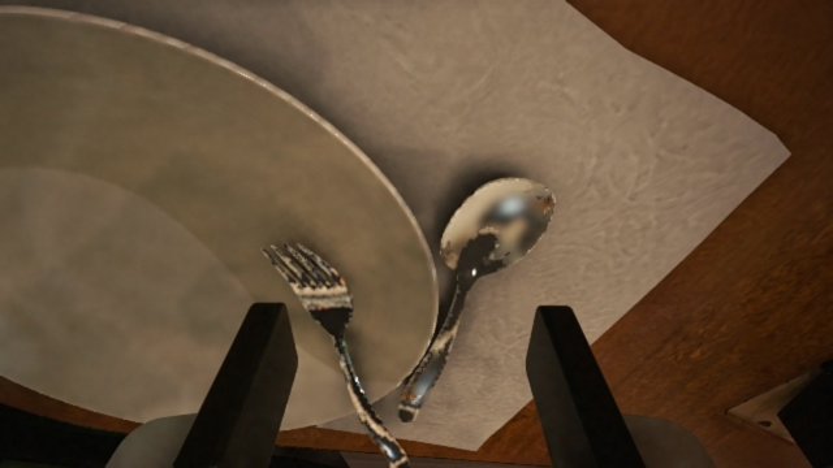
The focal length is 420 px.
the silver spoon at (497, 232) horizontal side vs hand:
Right
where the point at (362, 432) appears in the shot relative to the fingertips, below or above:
Below
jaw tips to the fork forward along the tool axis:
7.3 cm
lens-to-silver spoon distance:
18.1 cm
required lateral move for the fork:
Left
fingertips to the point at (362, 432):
24.0 cm
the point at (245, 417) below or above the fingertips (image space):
Below
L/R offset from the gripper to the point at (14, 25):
9.9 cm left
